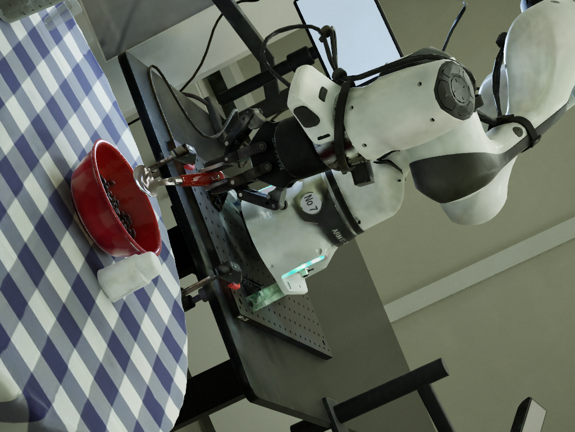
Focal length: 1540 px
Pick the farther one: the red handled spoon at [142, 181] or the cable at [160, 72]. cable
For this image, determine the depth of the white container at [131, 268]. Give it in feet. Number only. 6.0
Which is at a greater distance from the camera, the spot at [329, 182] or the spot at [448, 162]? spot at [329, 182]
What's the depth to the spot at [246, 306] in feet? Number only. 7.6
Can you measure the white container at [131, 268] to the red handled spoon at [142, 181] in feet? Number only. 0.4
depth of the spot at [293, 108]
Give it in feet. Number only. 5.7
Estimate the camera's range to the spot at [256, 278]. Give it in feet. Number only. 8.0
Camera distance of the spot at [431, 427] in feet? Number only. 10.8
